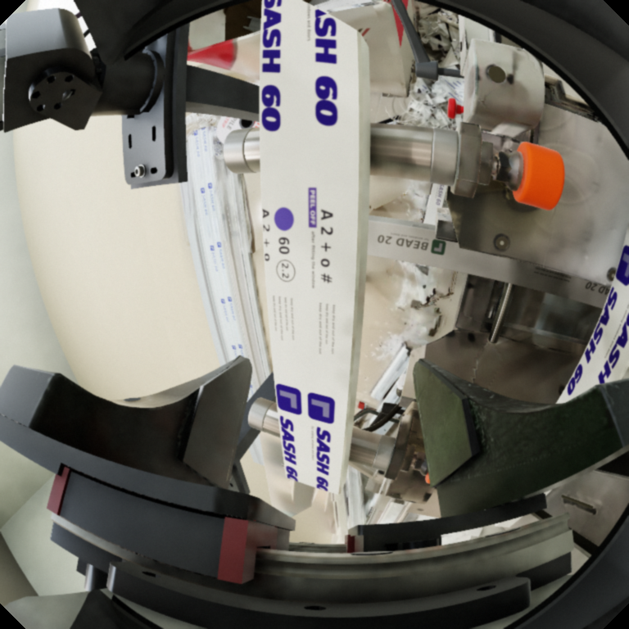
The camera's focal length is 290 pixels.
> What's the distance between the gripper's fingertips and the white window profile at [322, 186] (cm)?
8.5
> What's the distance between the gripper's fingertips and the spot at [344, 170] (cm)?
9.1
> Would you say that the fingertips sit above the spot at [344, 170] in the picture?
no
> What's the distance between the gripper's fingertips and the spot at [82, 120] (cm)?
24.5
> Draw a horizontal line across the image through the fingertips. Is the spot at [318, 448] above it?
no
